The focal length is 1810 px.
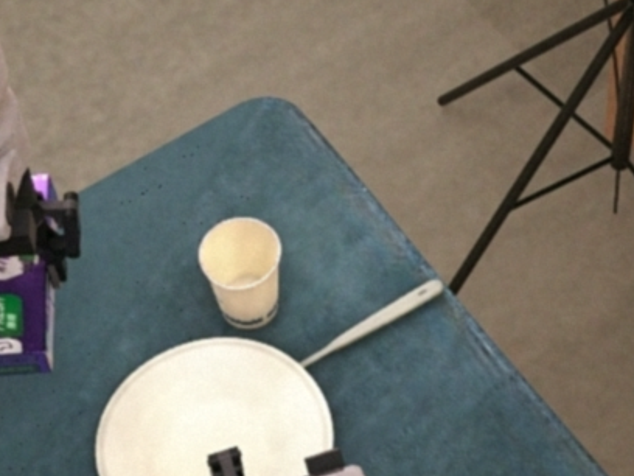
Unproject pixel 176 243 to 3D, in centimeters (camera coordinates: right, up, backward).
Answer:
(-13.3, -0.5, -170.8)

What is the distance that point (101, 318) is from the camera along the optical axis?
65.49 inches

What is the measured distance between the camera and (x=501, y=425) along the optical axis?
1.572 m

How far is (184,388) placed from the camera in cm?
160.2

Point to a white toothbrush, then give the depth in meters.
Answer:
(378, 318), 1.633 meters

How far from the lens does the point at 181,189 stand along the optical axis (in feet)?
5.727

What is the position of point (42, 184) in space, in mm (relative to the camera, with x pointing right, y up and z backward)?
(-235, 46, -1546)

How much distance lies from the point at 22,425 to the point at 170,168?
30.7cm

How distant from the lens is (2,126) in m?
1.331

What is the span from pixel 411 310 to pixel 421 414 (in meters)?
0.107

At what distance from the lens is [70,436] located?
1.592 m

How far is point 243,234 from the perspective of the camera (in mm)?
1627

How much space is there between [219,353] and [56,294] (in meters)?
0.179

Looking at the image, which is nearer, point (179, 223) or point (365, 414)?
point (365, 414)

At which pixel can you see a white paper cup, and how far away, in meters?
(238, 259), 1.650 meters

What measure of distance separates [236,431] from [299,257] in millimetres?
196

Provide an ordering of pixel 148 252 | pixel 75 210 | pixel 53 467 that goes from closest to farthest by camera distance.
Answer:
pixel 75 210 → pixel 53 467 → pixel 148 252

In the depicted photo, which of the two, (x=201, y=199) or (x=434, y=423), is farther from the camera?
(x=201, y=199)

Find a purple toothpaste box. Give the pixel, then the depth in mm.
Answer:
(24, 301), 1484 mm

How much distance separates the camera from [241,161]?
69.32 inches
